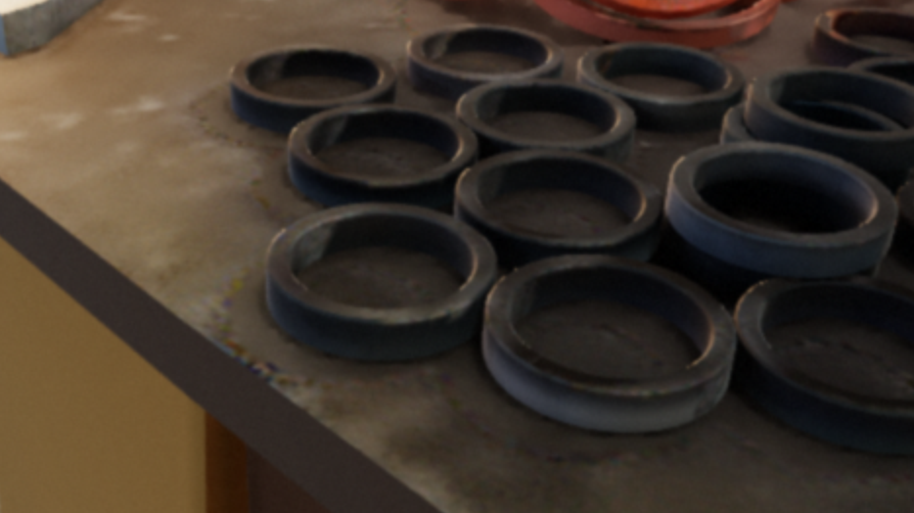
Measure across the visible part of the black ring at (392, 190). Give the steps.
Physical size: about 2.4 cm
Opposite edges: (287, 154), (477, 157)
Size in pixels = sqrt((477 - 287)^2 + (157 - 154)^2) = 190 px
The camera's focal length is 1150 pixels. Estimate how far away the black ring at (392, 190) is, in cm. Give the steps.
Distance = focal length * physical size / size in pixels = 1150 * 2.4 / 190 = 14.5 cm
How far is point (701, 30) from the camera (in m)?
0.197
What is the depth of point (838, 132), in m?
0.146
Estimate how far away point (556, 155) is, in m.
0.149
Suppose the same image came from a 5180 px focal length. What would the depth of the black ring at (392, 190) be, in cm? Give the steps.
Distance = focal length * physical size / size in pixels = 5180 * 2.4 / 190 = 65.4 cm
